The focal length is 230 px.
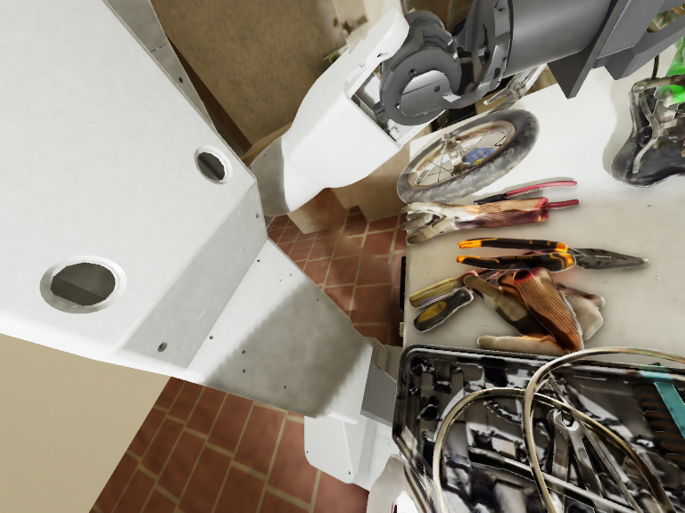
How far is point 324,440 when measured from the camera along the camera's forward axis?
79.8 cm

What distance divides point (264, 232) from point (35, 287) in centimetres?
19.2

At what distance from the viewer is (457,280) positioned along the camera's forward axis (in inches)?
14.45

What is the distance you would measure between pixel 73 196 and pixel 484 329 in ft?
1.407

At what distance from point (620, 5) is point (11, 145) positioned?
35.4cm

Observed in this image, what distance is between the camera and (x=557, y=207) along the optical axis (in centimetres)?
38.4

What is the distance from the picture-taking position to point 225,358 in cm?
24.6

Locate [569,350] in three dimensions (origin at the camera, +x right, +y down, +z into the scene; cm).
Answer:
(24.9, 10.3, 24.8)

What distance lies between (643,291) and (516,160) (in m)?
0.250

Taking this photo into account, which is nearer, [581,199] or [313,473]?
[581,199]

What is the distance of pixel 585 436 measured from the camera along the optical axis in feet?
0.682

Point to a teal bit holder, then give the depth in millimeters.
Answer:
(679, 407), 192 millimeters

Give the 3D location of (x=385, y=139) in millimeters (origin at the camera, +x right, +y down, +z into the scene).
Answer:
(46, -124, 239)

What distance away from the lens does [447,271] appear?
41.1 centimetres

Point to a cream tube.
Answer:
[525,412]

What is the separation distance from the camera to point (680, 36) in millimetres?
163

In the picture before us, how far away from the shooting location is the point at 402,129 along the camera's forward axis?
0.251m

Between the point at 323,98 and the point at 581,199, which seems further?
the point at 581,199

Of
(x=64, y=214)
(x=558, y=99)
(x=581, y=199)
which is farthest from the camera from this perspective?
(x=558, y=99)

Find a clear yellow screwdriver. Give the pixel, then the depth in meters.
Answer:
(416,303), 0.376 meters
